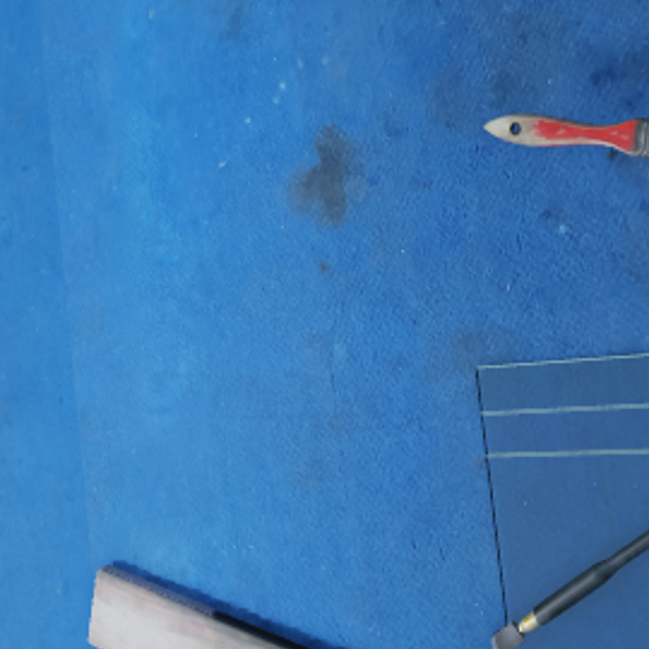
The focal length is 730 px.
the spot at pixel (635, 318) camera depth ... 51.0 centimeters
the clear glass strip at (645, 433) camera range ... 51.0 centimeters
farther from lens, the spot at pixel (104, 445) or the spot at pixel (380, 558) ... the spot at pixel (104, 445)
3D distance between the spot at pixel (380, 558) and the clear glass strip at (645, 433) ... 24.9 centimeters
Distance (the spot at pixel (174, 580), the spot at pixel (575, 320)) ... 45.9 centimeters
